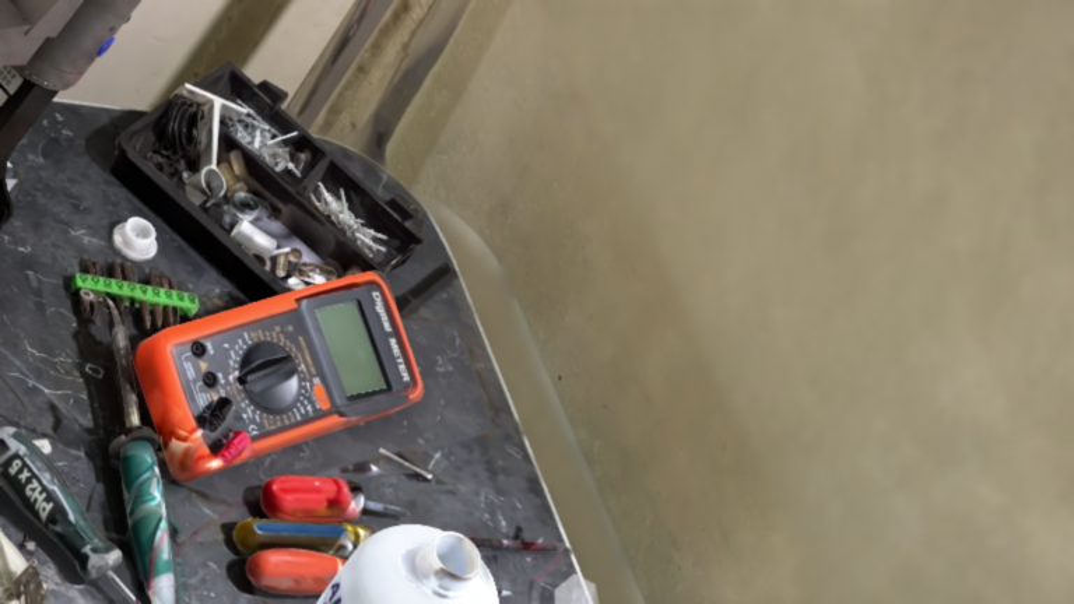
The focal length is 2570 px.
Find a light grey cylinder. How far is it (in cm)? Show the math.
Location: (253, 234)
Edge pixels: (235, 227), (277, 254)
Size in the image = sqrt((277 - 235)**2 + (254 - 227)**2) = 50 px
Real size ~ 3.4 cm
Distance from the camera = focal length * real size / size in the image = 2570 * 3.4 / 50 = 174.8 cm
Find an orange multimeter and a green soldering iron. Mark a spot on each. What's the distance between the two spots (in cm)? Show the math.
Orange multimeter: at (301, 365), depth ~ 161.3 cm
Green soldering iron: at (148, 531), depth ~ 150.2 cm
Gap in the image plane ~ 12.3 cm
Depth gap = 161.3 - 150.2 = 11.1 cm
Straight-line distance = sqrt(gap in the image plane**2 + depth gap**2) = sqrt(12.3**2 + 11.1**2) = 16.6 cm
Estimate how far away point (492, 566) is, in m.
1.655
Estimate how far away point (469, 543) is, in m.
1.348
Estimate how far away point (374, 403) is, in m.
1.643
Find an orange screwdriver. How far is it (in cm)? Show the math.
Location: (263, 568)
Edge pixels: (294, 593), (297, 549)
Size in the image = sqrt((297 - 294)**2 + (593 - 549)**2) = 44 px
Real size ~ 2.6 cm
Distance from the camera = focal length * real size / size in the image = 2570 * 2.6 / 44 = 151.9 cm
